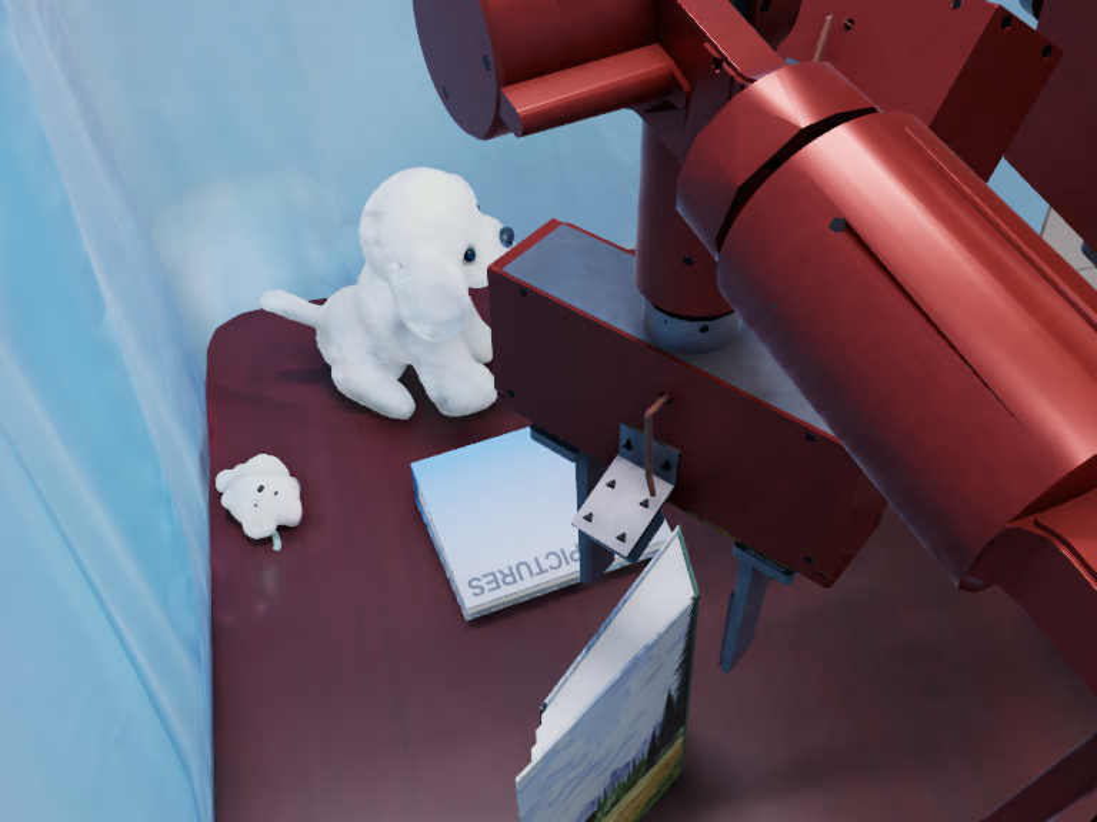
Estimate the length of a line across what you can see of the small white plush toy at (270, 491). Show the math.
Actual span: about 5.1 cm
Edge pixels: (238, 521), (289, 474)
Span in the image = sqrt((289 - 238)^2 + (521 - 474)^2) = 69 px
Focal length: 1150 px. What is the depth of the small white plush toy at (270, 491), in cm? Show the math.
Depth = focal length * actual span / span in the image = 1150 * 5.1 / 69 = 85.0 cm
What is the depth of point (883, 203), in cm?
23.5
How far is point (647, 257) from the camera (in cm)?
38.7
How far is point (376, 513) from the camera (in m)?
0.863
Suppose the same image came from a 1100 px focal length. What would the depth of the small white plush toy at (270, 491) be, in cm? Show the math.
Depth = focal length * actual span / span in the image = 1100 * 5.1 / 69 = 81.3 cm
